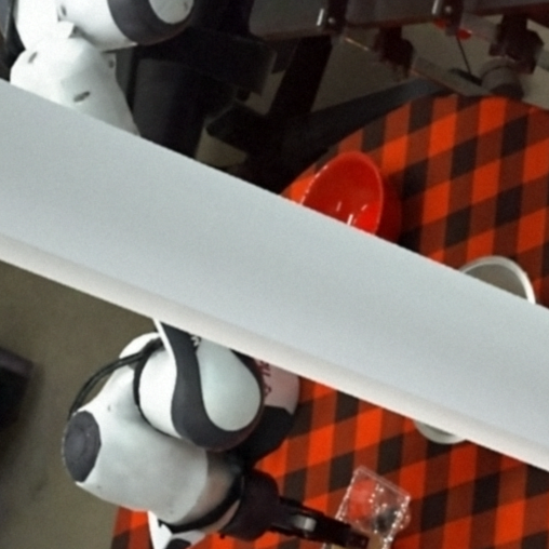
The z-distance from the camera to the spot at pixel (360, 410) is 3.78 m.
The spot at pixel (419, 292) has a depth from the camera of 1.75 m.
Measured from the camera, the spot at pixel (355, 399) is 3.80 m away.
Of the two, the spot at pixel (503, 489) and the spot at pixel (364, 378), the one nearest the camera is the spot at pixel (364, 378).
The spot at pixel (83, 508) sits 5.56 m from the camera.
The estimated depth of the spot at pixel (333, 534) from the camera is 3.54 m.
